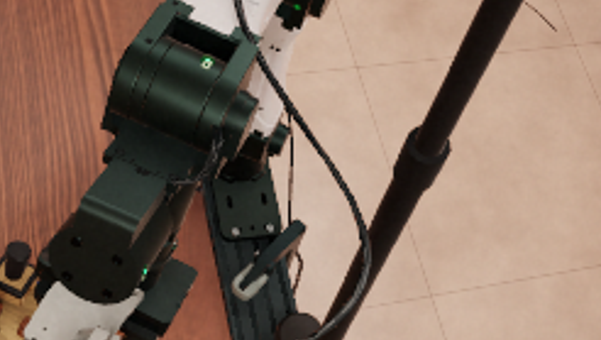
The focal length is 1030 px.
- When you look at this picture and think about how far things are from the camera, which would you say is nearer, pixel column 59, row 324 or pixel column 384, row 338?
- pixel column 59, row 324
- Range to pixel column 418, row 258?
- roughly 2.26 meters
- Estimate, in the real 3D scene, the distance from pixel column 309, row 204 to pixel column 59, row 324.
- roughly 1.61 meters
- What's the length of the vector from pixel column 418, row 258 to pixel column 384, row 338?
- roughly 0.21 meters
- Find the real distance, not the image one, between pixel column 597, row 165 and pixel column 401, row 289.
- roughly 0.63 meters
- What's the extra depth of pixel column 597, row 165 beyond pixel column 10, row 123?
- roughly 1.29 meters
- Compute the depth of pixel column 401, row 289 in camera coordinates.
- roughly 2.21 meters
